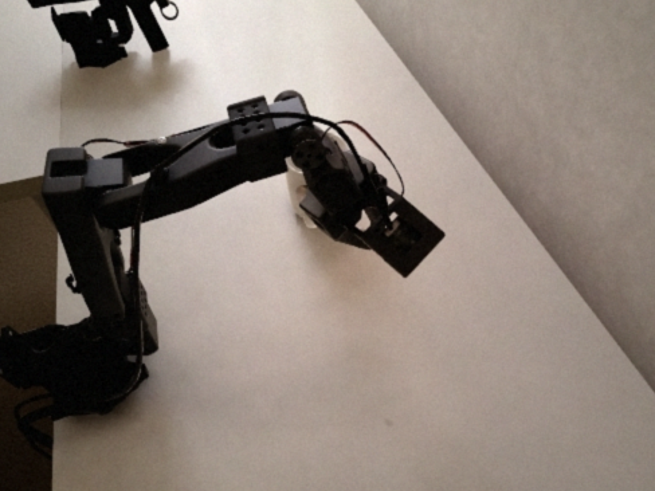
Estimate the camera's range to pixel (x=172, y=421). (in meters)
Answer: 0.465 m
camera to pixel (x=212, y=149) distance pls
(in meters)
Answer: 0.320 m
Does the camera see pixel (x=478, y=409) from a shorter distance than pixel (x=10, y=118)? Write 1 for yes and 0 for no.
Answer: 1
How far would I have to move to get from pixel (x=172, y=421) to pixel (x=478, y=409) in a straight line in meters?
Answer: 0.313 m
